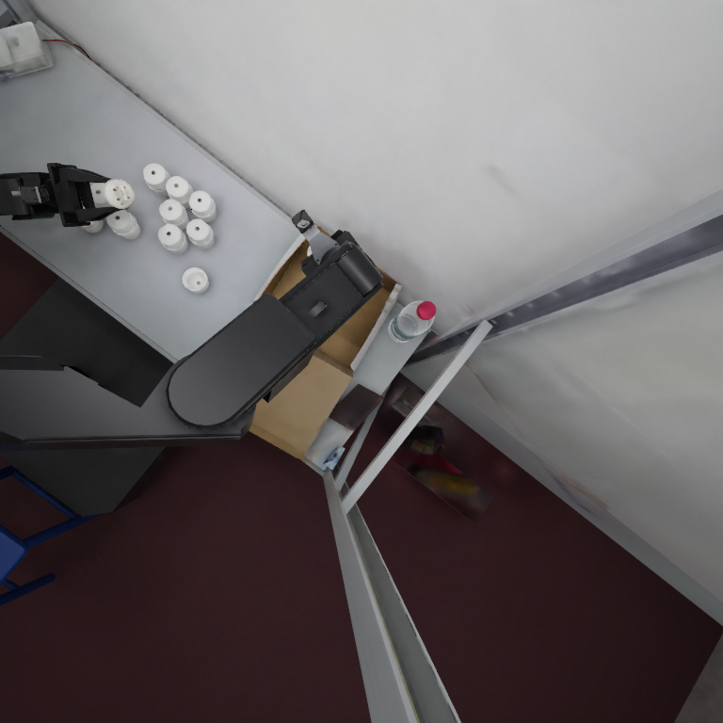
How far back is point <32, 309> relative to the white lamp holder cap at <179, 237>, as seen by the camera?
Roughly 0.467 m

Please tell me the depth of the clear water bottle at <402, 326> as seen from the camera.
Roughly 0.827 m

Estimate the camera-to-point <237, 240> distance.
Roughly 0.944 m

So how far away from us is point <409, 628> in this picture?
Roughly 0.325 m

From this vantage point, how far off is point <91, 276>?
Roughly 0.899 m

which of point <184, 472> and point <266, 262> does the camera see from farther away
Point <184, 472>

